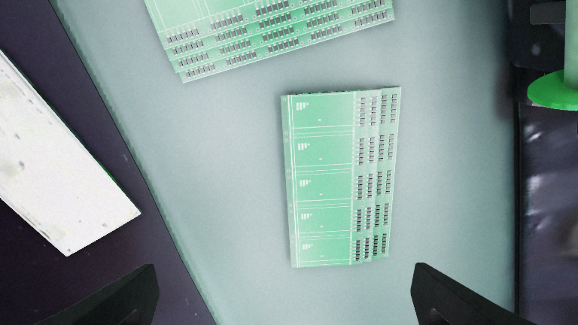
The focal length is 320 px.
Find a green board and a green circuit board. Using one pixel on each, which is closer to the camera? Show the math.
Green board: at (354, 25), depth ~ 27.1 cm
Green circuit board: at (386, 229), depth ~ 35.1 cm
Compare the depths: 27.1 < 35.1
Closer to the camera: green board
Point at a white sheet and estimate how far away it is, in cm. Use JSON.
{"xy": [44, 183], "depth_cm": 31.4}
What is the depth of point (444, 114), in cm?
30.6
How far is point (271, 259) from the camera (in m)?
0.368
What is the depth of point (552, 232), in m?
0.351
